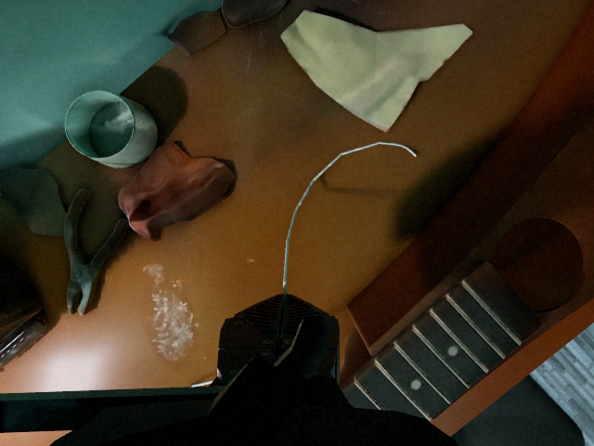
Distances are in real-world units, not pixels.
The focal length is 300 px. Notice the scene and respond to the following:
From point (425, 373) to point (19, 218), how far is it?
14.10 inches

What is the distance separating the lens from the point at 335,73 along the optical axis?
26.6 cm

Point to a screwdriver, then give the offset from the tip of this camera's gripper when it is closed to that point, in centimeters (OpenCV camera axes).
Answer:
(32, 327), offset (-22.4, 3.0, 6.1)

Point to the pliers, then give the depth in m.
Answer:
(84, 282), 0.268 m

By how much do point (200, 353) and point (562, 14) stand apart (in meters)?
0.450

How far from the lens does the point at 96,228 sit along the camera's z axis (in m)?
0.275

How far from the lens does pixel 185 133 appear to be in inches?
10.69

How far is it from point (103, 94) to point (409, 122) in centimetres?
26.2

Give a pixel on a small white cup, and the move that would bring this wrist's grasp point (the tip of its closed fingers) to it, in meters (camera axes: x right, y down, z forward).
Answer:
(100, 131), offset (-0.168, -0.144, 0.067)

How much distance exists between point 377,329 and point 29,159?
1.095 feet

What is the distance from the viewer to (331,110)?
271mm

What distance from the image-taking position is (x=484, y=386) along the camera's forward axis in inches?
11.06

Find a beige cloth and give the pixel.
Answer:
[355, 66]

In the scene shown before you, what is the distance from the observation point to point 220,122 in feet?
0.890

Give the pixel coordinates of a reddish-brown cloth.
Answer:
(183,178)

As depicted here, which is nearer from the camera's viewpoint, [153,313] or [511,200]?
[511,200]

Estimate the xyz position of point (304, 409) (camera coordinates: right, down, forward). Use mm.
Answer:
(2, 42, 68)

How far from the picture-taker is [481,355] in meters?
0.183

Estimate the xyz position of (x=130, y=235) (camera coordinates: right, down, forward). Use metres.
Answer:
(-0.153, 0.012, 0.275)

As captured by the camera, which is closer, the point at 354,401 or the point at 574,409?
the point at 354,401

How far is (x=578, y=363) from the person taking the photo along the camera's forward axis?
0.905 meters

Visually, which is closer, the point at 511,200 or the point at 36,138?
the point at 511,200

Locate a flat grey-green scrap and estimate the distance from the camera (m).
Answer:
(31, 207), 0.272 m
